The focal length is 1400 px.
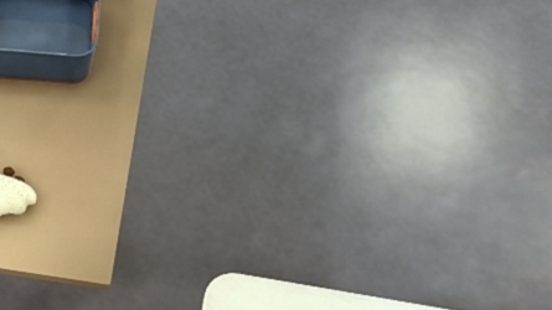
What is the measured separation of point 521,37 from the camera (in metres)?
3.871

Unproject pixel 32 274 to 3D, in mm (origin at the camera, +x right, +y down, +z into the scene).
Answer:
(-396, 195, 2277)

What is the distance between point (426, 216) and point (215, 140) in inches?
22.04

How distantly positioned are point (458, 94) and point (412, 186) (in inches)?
13.02

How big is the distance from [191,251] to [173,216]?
103 mm

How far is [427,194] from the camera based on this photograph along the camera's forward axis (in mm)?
3543

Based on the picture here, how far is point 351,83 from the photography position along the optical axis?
3.689 meters

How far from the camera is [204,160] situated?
137.21 inches

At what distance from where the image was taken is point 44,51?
249.1 cm

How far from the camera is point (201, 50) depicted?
3666 mm

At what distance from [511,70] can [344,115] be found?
1.672ft

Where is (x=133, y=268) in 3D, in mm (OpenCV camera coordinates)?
(-335, 267, 3293)

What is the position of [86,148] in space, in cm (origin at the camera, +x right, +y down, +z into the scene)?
(-32.8, -1.2, 241.5)

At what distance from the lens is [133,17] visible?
8.467 ft

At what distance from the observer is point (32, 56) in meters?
2.399

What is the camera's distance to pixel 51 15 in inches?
99.86
